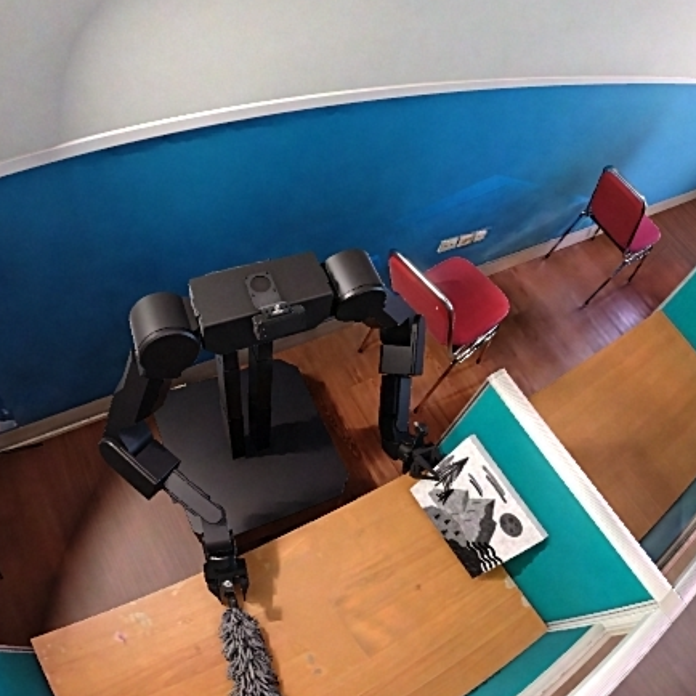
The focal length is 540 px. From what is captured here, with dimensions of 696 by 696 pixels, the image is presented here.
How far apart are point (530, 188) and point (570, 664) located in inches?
80.44

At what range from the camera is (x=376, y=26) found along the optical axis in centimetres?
122.3

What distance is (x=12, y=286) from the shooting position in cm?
135.9

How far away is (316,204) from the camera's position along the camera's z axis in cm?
174.7

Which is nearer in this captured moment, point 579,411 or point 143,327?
point 143,327

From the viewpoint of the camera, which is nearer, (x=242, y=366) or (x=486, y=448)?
(x=486, y=448)

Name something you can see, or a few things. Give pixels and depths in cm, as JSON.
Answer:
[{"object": "red chair", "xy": [461, 291], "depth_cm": 223.3}]

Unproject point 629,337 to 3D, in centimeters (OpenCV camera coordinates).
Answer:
(107.4, -2.1, 186.8)

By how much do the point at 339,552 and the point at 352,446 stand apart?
963 mm

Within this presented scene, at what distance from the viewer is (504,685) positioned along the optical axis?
107.3 cm

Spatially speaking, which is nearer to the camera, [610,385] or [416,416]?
[610,385]

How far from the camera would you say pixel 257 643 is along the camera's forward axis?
1127 mm

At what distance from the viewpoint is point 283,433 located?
2.006m

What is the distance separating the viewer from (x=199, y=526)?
1771 millimetres

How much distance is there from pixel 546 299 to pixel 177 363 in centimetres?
243.2

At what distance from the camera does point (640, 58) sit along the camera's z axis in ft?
5.976

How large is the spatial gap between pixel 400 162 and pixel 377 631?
1451 millimetres

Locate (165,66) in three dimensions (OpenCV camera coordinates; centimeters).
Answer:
(-44.1, -61.6, 106.7)
